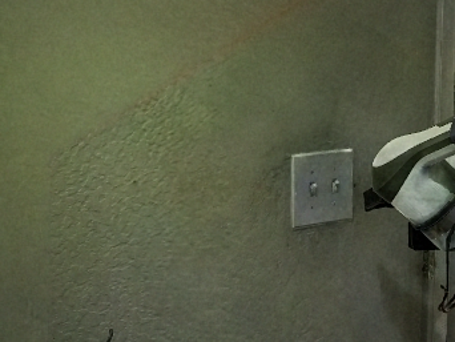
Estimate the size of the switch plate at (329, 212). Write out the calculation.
True span ~ 12.4 cm
Edge pixels: (321, 152), (321, 223)
Span in the image = 223 - 152 = 71 px
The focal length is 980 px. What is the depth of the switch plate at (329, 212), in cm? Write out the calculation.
Depth = focal length * true span / span in the image = 980 * 12.4 / 71 = 171.2 cm
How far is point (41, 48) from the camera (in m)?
1.356
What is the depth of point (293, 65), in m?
1.605
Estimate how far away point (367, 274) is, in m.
1.762
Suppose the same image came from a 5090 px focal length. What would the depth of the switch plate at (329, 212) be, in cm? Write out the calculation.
Depth = focal length * true span / span in the image = 5090 * 12.4 / 71 = 889.0 cm
